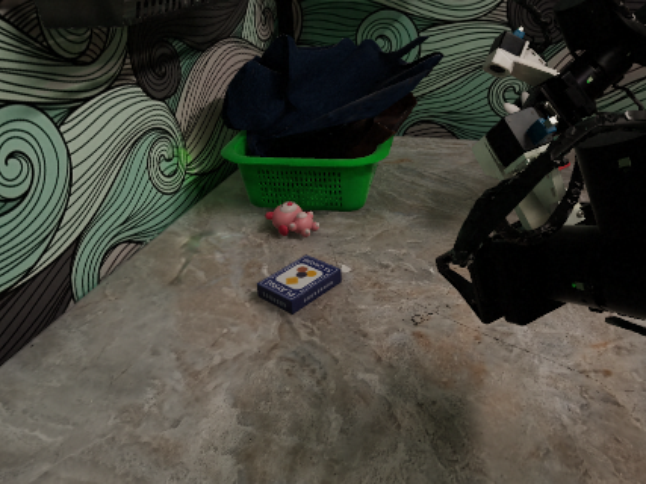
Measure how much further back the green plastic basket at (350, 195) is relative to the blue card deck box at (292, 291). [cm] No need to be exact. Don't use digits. Twenty centimetres
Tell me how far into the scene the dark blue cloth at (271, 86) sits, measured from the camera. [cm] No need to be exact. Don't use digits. Ninety centimetres
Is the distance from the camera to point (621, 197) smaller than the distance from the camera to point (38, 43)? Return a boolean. True
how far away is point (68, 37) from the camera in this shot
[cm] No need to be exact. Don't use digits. Sixty-eight centimetres
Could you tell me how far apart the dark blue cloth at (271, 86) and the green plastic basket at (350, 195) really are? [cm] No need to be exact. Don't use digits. Twenty-three centimetres
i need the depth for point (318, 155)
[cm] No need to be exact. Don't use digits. Ninety centimetres
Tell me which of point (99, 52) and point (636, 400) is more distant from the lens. Point (99, 52)
